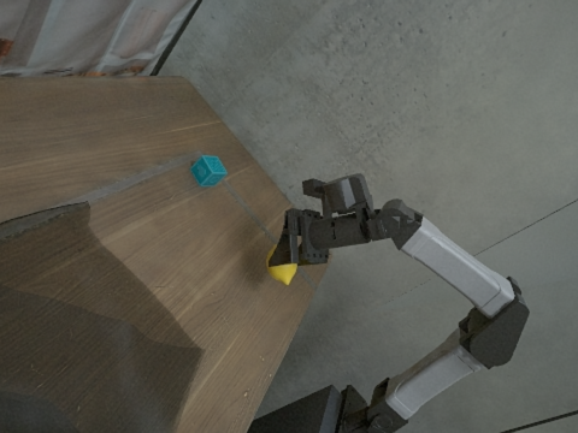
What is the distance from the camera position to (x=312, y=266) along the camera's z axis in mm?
1064

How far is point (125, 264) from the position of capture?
634 millimetres

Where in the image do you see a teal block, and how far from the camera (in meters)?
(212, 170), 0.877 meters

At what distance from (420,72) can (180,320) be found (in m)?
0.827

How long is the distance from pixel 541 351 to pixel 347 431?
73.4 centimetres

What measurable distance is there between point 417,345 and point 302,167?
2.339 feet

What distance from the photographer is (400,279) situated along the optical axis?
1153 mm

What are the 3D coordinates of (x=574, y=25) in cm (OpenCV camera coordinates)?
(65.6, -43.7, 79.9)

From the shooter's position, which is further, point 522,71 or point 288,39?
point 288,39

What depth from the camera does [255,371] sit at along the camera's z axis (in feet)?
2.298

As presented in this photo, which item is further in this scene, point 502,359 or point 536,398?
point 536,398

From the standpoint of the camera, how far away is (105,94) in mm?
841

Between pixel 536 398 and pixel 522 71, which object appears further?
pixel 536 398

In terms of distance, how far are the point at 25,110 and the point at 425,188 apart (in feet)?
3.070

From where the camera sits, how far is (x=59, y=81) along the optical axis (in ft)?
2.509

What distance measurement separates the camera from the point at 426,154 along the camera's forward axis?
100.0 centimetres

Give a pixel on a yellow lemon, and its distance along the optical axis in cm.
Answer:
(279,274), 71.4 cm

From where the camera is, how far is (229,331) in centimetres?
70.9

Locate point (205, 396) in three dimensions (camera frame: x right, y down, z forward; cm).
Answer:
(-13.4, 29.1, 59.9)
